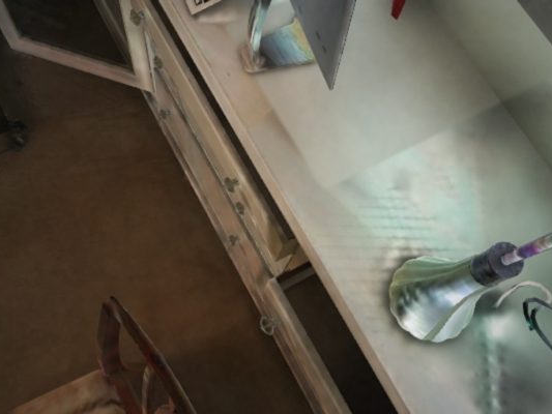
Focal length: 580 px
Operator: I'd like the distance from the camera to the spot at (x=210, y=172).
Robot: 1.58 m
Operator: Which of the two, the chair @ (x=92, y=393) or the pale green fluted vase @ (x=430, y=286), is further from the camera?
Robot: the chair
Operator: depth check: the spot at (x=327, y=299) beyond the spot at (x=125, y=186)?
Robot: no
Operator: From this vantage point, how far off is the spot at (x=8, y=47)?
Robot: 2.01 m
